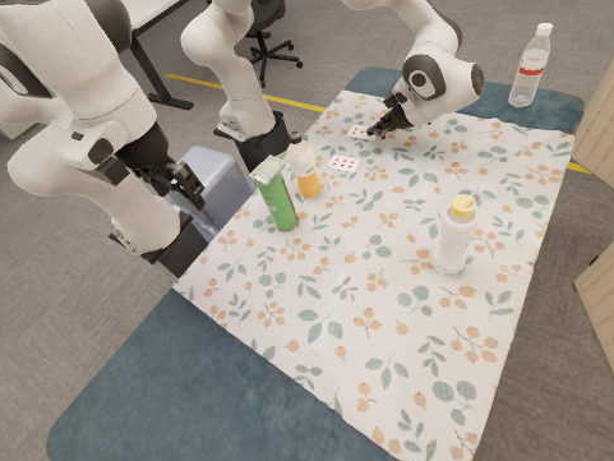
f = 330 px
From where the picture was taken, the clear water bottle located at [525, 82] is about 900 millimetres away.
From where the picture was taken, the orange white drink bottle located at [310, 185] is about 889 millimetres away.
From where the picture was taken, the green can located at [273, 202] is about 781 millimetres away.
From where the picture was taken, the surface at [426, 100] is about 751 millimetres away.
